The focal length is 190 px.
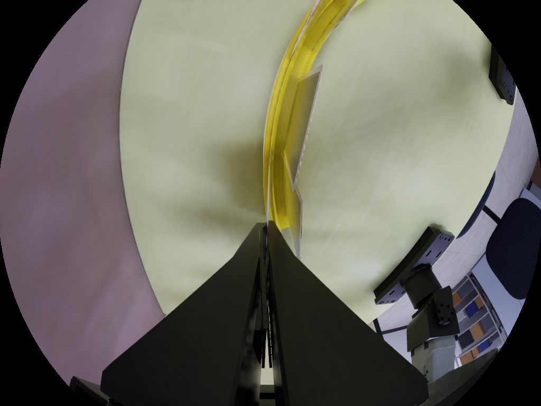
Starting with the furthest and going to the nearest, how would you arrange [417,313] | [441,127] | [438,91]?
[417,313] → [441,127] → [438,91]

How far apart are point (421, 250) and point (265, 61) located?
341 millimetres

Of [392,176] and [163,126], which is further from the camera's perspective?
[392,176]

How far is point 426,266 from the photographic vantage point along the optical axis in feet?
0.78

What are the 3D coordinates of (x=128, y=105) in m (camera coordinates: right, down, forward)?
(-0.153, -0.104, 0.141)

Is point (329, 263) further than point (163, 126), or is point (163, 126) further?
point (329, 263)

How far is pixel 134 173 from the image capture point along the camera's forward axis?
184 millimetres

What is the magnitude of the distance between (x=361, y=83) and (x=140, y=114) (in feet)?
0.73

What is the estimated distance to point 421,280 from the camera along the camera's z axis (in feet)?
0.73

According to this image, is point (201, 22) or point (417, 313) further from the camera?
point (417, 313)

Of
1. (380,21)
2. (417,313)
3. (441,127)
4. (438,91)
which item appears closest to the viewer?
(380,21)

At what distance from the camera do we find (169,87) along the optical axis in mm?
138

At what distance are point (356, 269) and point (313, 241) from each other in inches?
4.46

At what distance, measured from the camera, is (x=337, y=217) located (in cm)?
22.0

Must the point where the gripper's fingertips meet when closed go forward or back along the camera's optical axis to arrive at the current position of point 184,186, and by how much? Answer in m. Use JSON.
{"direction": "forward", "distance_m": 0.108}

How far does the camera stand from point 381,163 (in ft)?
0.59

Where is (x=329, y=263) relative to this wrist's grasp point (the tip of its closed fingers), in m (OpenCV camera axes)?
(0.091, 0.075, 0.178)

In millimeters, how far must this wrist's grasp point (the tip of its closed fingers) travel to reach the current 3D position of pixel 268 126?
77

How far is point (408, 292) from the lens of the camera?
241 mm

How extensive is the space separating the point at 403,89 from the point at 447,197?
19.2 centimetres

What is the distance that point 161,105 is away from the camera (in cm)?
14.7

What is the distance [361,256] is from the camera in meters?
0.26

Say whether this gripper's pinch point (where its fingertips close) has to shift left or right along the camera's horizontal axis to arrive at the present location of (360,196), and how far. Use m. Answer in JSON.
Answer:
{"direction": "right", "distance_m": 0.107}

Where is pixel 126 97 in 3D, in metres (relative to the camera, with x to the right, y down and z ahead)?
(-0.154, -0.113, 0.136)

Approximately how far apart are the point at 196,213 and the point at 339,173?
6.74 inches

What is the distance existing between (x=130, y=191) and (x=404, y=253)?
43.8cm

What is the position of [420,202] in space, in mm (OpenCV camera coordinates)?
(214, -1, 209)
